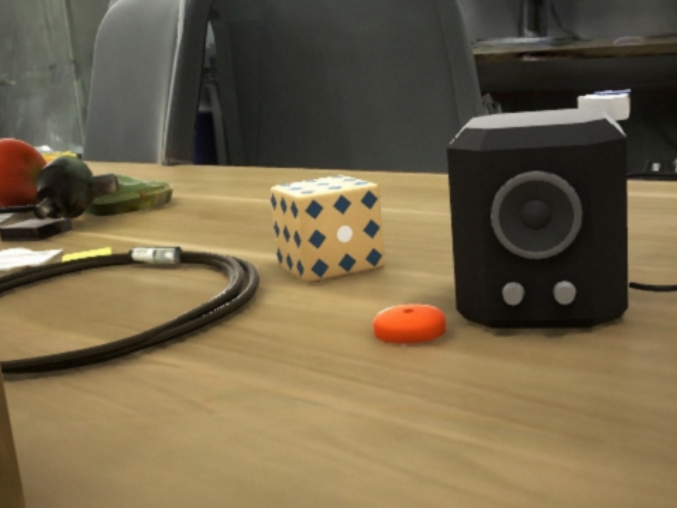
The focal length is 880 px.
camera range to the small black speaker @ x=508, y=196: 41.4 centimetres
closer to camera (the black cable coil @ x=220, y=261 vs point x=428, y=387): point x=428, y=387
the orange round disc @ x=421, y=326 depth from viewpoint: 42.9 centimetres
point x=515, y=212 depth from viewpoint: 41.7 centimetres
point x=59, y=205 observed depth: 78.7 centimetres
